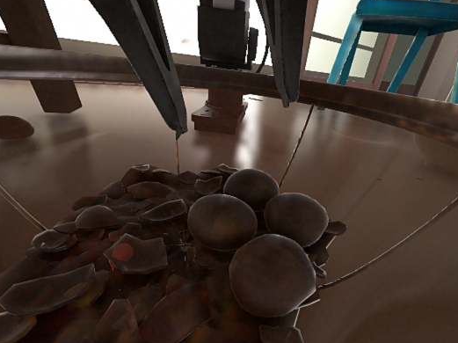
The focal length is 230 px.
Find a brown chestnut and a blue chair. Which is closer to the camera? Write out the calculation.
Brown chestnut: pixel (284, 208), depth ~ 9.3 cm
Blue chair: pixel (413, 11), depth ~ 55.6 cm
Depths: 9.3 < 55.6
Closer: brown chestnut
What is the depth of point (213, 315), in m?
0.068
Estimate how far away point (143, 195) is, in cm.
11.7
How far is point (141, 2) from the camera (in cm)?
8.8
